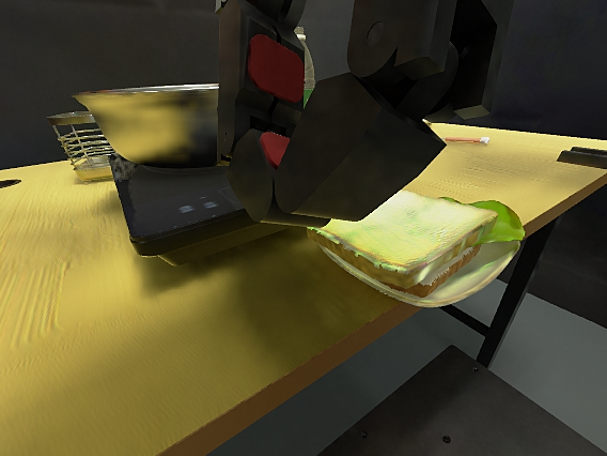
**the depth at the steel pot at (171, 114)? Round it.**
29 cm

**Check the photo: how much farther is the wire basket at (83, 170) than the spot at pixel (347, 211)? Round it.**
39 cm

**From the spot at pixel (215, 176), how far is the steel pot at (171, 114)? Round it.**
7 cm

**Give the depth of the spot at pixel (204, 122) relative to the camera. Round it.**
30 cm

**How far does the camera sit from the spot at pixel (357, 259)? Round it.**
19 cm

**What's the camera's distance to the spot at pixel (215, 176)? Round it.**
32 cm

**Which of the spot at pixel (560, 453) and the spot at pixel (391, 275) is at the greater distance from the camera?**
The spot at pixel (560, 453)

**What distance separates the spot at pixel (442, 431) from the camera? Round it.**
38 cm

